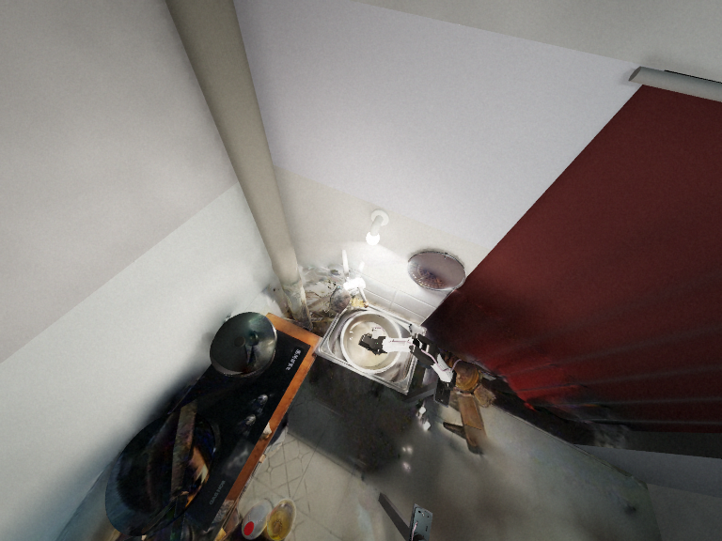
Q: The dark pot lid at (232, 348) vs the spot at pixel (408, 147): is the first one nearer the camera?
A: Nope
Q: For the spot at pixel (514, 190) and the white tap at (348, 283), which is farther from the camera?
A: The white tap at (348, 283)
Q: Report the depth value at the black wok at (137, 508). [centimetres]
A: Roughly 76.3 cm
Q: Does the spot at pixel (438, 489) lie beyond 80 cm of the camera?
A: Yep
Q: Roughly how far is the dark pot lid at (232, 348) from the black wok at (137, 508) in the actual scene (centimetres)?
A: Roughly 56.7 cm
